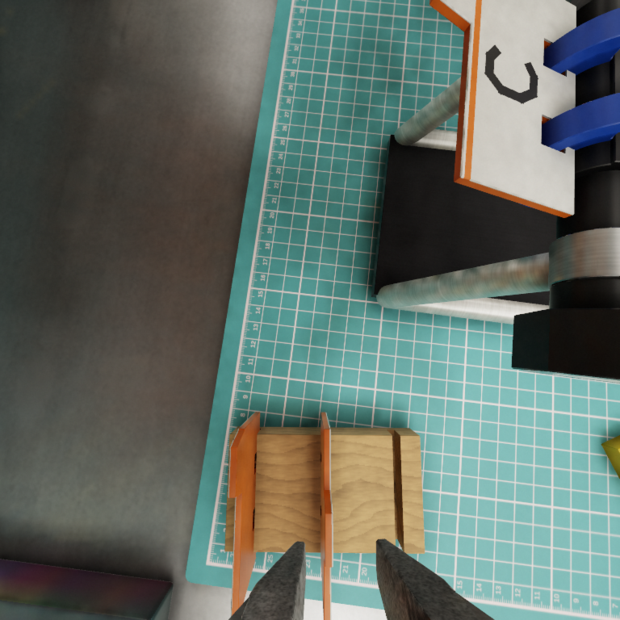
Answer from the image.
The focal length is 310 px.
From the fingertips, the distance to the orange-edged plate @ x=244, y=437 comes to 5.7 centimetres.
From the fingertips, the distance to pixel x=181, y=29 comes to 31.6 centimetres.
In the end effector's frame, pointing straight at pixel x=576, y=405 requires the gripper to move up.
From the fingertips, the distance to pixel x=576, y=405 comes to 16.3 centimetres.
